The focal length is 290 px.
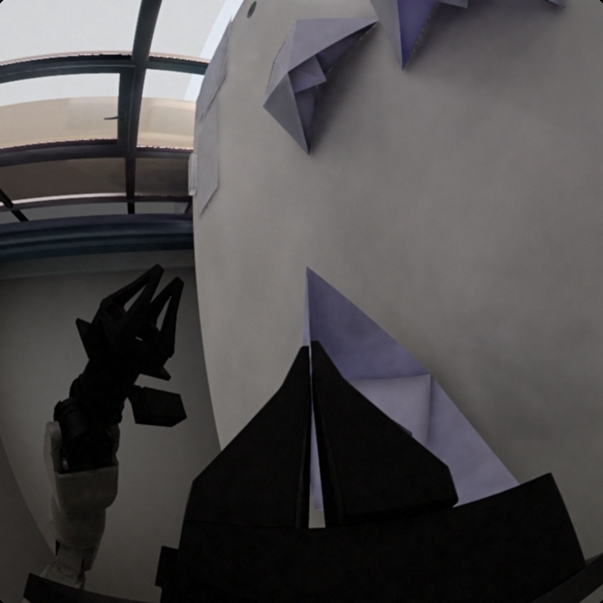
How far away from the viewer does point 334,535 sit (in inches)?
1.34

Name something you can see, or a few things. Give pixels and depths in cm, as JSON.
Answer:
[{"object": "paper boat", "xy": [297, 71], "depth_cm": 21.9}, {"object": "single paper sheet", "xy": [204, 159], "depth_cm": 68.3}]

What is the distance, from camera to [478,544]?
0.029 m

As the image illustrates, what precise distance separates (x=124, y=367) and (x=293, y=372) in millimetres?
227

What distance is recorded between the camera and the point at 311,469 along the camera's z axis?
0.364 ft

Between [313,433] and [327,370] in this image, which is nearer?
[327,370]

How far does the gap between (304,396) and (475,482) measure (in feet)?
0.378

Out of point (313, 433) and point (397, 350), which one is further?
point (397, 350)

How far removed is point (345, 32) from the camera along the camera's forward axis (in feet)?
0.586

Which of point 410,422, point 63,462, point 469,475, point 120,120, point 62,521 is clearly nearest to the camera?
point 469,475

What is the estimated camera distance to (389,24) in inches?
5.21

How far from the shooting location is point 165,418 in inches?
8.30

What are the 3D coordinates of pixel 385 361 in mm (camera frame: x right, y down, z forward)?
(45, 32, 150)

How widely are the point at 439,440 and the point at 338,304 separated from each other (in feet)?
0.330

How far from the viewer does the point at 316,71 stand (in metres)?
0.224

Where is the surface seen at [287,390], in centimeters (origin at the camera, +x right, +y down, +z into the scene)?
(-0.4, 2.4, 7.6)

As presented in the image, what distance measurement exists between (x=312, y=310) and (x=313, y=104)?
26.4 cm

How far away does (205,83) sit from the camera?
2.345ft
